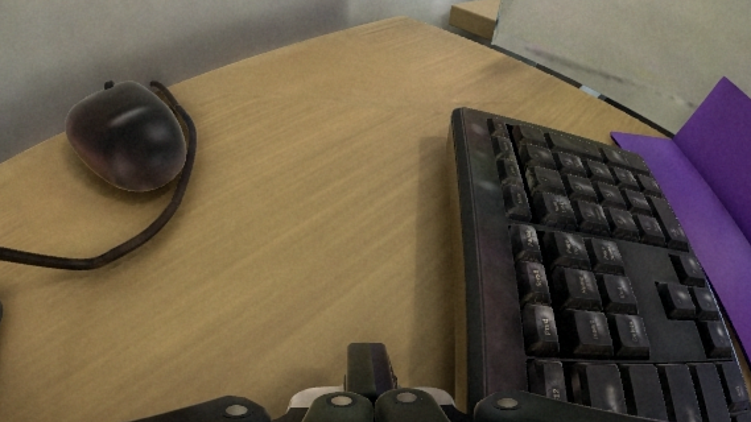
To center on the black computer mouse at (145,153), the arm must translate left.
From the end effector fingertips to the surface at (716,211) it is 10.3 inches.
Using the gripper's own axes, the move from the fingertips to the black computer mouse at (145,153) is 4.0 inches left, 3.0 inches up and 2.4 inches forward.
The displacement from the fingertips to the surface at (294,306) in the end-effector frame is 1.0 inches left, 0.5 inches up and 1.6 inches forward.
